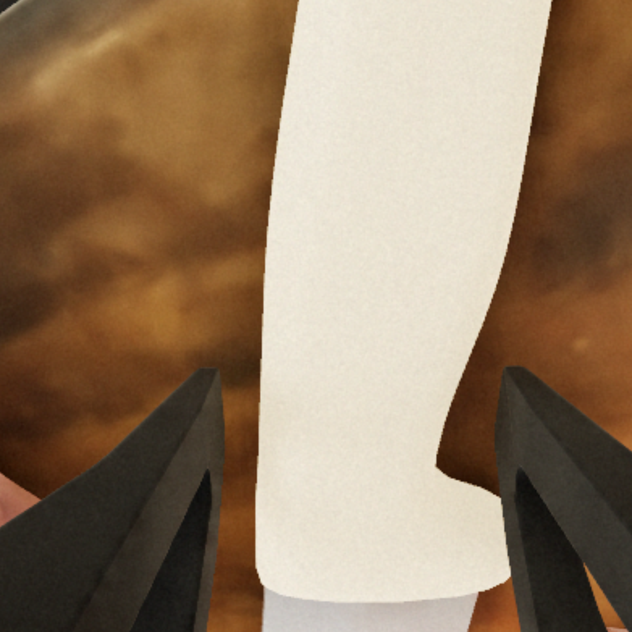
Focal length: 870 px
Comparing the white handled kitchen knife at 433,131 with point 369,629, the object at greater depth is point 369,629.
The estimated distance from the white handled kitchen knife at 433,131 to point 130,519 is 2.0 inches.
The estimated depth of point 312,25 from the camera is 3.5 inches.
Seen from the camera, of point 130,519 and point 503,377 the further one is point 503,377.
The 3D distance between point 369,629 and point 291,390 comes to 2.5 inches.
